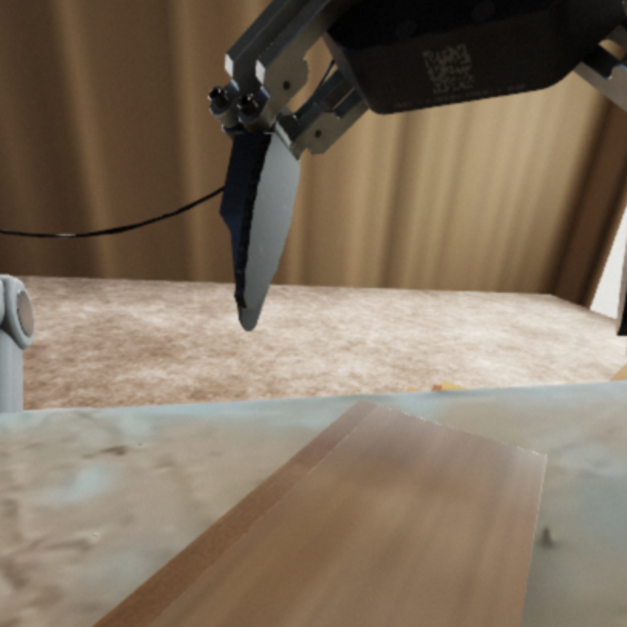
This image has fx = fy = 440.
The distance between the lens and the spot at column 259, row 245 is 15cm.
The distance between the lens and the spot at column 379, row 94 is 16cm.
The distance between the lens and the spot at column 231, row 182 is 16cm.
